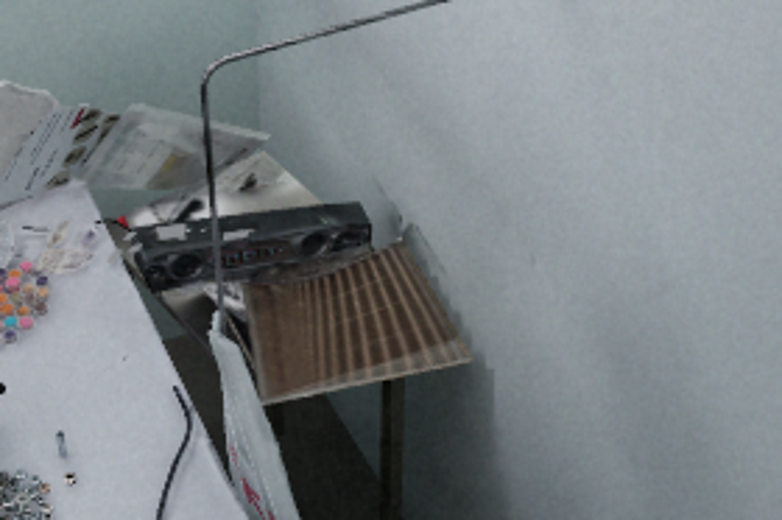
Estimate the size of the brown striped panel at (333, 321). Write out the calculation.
Physical size ≈ 30.2 cm
Endpoints: (249, 339), (438, 299)
Apparent size = sqrt((438 - 249)^2 + (339 - 299)^2) = 193 px
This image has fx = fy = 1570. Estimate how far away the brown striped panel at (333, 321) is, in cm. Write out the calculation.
Distance from the camera = focal length * physical size / apparent size = 1570 * 30.2 / 193 = 245.7 cm
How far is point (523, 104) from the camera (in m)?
2.005
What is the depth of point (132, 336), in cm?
232.9
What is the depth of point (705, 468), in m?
1.837
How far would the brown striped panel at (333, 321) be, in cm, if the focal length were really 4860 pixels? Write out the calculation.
Distance from the camera = focal length * physical size / apparent size = 4860 * 30.2 / 193 = 760.5 cm
